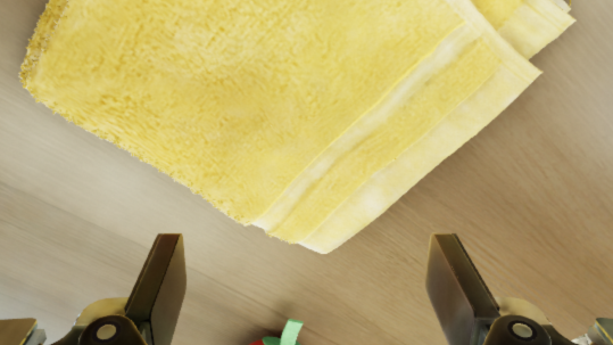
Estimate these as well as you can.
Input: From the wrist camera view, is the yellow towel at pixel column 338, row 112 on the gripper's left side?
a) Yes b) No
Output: b)
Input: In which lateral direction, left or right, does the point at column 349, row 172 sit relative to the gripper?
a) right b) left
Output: a)
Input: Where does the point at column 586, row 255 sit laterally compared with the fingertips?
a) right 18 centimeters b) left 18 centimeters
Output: a)
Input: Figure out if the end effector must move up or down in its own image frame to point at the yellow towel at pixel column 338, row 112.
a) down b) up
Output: b)
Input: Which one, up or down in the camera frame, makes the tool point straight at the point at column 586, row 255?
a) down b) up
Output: a)
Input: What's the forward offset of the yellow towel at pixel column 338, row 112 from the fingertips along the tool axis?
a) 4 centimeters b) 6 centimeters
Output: b)
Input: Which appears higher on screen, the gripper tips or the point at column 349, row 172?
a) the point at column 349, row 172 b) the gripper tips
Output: a)
